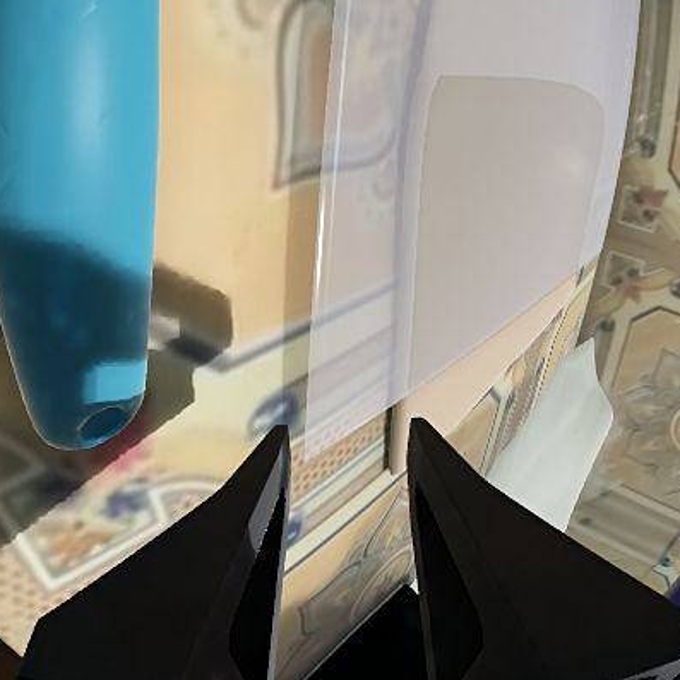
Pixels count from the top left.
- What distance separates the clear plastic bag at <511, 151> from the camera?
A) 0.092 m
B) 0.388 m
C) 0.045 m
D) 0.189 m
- D)
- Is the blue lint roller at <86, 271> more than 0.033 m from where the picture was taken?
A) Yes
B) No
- A)
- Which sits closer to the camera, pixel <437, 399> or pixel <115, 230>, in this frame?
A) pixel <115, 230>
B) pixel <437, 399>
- A)
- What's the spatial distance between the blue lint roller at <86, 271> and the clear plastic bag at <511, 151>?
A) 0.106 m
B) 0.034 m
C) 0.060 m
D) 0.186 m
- D)
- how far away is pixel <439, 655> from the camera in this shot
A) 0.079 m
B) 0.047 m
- A)
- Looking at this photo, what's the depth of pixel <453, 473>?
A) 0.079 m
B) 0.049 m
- A)
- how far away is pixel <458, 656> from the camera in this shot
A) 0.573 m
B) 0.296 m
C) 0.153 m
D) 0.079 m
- D)
